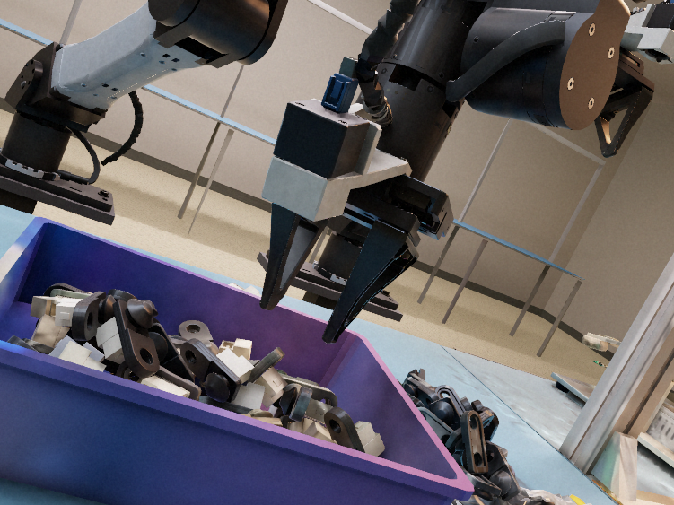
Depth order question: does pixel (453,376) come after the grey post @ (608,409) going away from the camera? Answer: Yes.
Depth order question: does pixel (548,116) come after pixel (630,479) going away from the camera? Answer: No.
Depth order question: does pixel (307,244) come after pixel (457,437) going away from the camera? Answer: No.
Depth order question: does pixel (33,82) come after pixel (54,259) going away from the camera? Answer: Yes.
